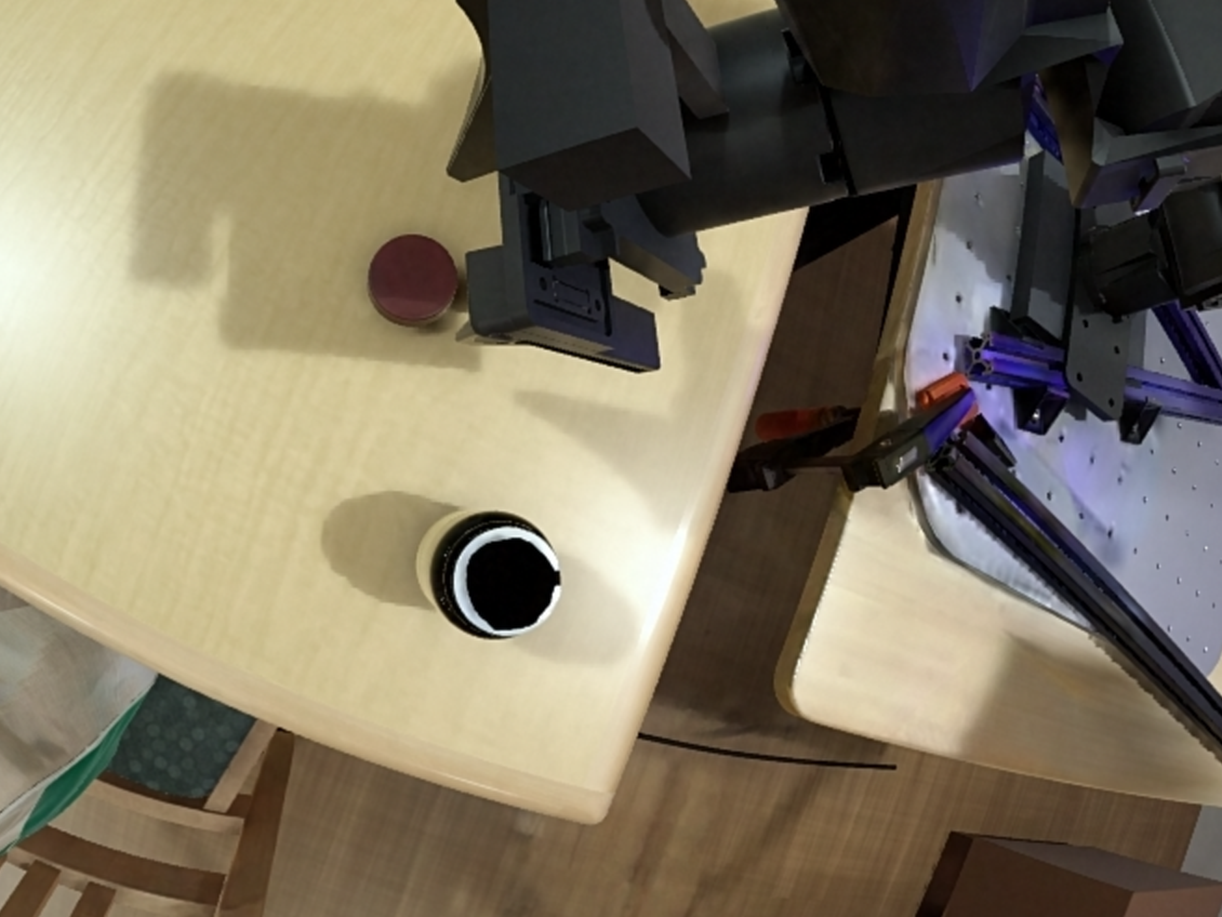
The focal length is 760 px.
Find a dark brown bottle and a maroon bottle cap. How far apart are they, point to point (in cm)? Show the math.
Dark brown bottle: at (488, 564), depth ≈ 31.8 cm
Maroon bottle cap: at (404, 285), depth ≈ 32.3 cm
Gap across the image ≈ 12.7 cm
Depth gap = 32.3 - 31.8 = 0.5 cm
Distance = sqrt(gap across the image^2 + depth gap^2) = sqrt(12.7^2 + 0.5^2) = 12.7 cm
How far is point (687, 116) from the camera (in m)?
0.185
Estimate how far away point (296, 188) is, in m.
0.326
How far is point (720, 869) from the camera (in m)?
1.068
